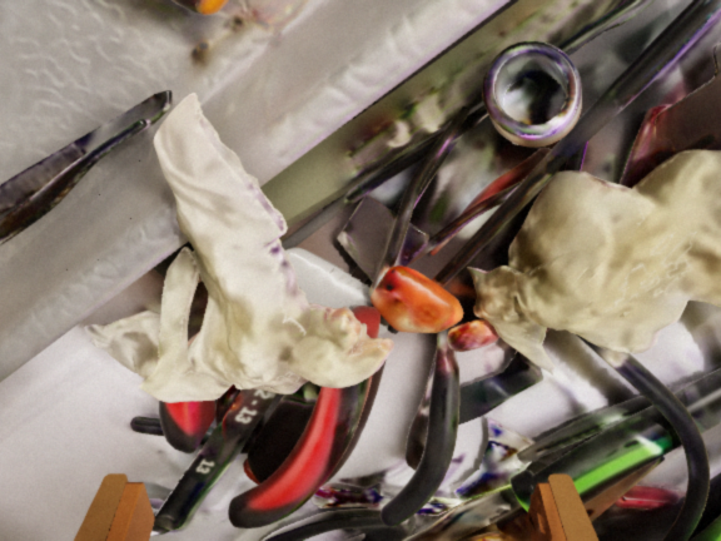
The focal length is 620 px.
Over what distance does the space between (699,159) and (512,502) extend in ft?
0.49

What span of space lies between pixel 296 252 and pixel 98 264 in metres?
0.05

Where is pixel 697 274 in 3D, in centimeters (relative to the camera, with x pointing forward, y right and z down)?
(15.9, 8.6, 0.1)

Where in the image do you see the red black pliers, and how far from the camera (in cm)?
(319, 433), 17.2 cm

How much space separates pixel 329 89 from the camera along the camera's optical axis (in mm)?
131

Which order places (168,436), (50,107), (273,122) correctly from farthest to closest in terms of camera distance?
1. (168,436)
2. (50,107)
3. (273,122)

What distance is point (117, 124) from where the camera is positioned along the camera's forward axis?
0.509ft

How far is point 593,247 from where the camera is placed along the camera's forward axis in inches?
5.95

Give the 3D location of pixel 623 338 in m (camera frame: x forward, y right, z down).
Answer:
(0.173, 0.074, 0.019)

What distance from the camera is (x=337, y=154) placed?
6.20 inches

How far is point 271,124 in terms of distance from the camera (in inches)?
5.34

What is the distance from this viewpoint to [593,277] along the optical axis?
0.490ft

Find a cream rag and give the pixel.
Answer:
[247, 319]

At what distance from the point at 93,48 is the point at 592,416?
0.636 feet

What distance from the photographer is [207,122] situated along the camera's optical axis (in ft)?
0.39

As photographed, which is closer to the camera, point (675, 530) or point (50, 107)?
point (50, 107)

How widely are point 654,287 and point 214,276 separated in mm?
108

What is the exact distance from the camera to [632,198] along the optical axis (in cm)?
15.0

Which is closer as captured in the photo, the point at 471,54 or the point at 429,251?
the point at 471,54
